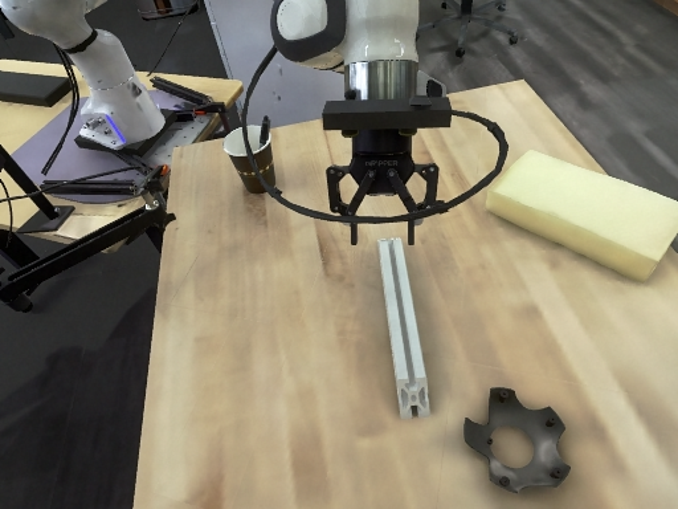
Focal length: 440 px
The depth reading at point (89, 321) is 178.7 cm.
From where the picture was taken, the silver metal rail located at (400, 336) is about 58.8 cm away.
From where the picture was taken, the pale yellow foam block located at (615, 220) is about 65.5 cm away.
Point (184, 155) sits 95.8 cm from the camera.
